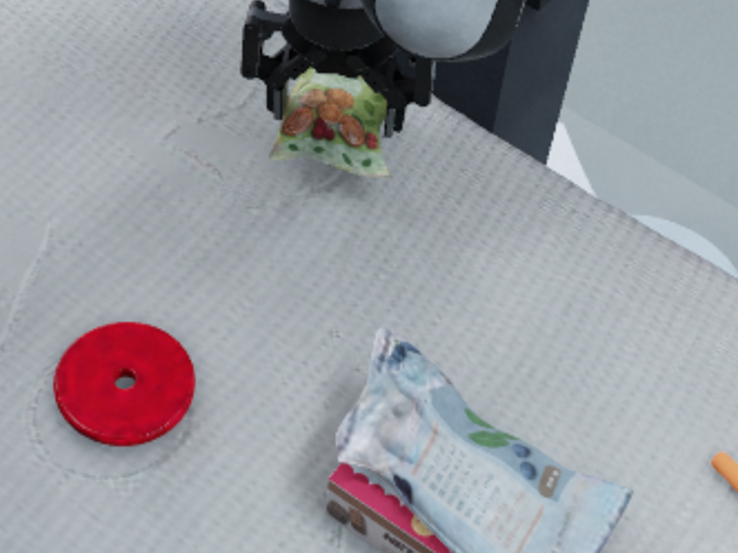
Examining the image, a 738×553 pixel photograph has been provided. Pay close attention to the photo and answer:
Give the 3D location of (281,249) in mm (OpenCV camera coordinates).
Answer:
(-66, -20, 1092)

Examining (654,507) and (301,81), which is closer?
(654,507)

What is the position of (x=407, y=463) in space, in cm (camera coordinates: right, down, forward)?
(2.4, 11.6, 90.9)

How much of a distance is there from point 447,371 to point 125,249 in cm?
25.6

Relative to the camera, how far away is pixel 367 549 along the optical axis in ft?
3.143

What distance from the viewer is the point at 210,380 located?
1023mm

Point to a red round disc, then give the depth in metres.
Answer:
[156, 367], 1.014 metres

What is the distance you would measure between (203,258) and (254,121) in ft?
0.461

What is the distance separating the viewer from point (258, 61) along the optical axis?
107.8cm

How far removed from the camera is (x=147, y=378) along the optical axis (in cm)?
100.9

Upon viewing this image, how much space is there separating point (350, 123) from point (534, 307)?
19.7cm

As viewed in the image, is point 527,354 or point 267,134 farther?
point 267,134

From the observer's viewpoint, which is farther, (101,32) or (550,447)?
(101,32)

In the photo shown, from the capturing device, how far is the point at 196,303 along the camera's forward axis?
41.72 inches

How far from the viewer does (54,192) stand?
43.67 inches

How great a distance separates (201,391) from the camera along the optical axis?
1.018 meters

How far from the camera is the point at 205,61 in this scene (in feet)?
3.925

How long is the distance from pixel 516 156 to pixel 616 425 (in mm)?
248
